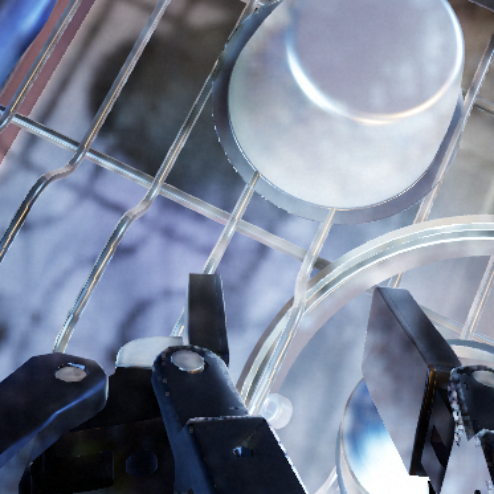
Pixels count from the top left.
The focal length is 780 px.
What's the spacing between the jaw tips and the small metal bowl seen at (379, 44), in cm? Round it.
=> 11 centimetres.
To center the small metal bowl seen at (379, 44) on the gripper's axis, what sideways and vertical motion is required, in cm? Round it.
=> Right 4 centimetres / up 5 centimetres.
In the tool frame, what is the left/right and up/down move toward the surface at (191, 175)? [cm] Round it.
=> Left 2 centimetres / down 1 centimetre.
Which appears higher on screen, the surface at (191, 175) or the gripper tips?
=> In the picture, the surface at (191, 175) appears higher than the gripper tips.
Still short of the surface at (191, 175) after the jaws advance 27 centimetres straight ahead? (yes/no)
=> No.
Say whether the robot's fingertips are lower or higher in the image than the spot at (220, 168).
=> In the image, the robot's fingertips appear lower than the spot at (220, 168).
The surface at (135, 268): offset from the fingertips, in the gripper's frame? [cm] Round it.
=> Left 4 centimetres / down 4 centimetres / forward 14 centimetres.
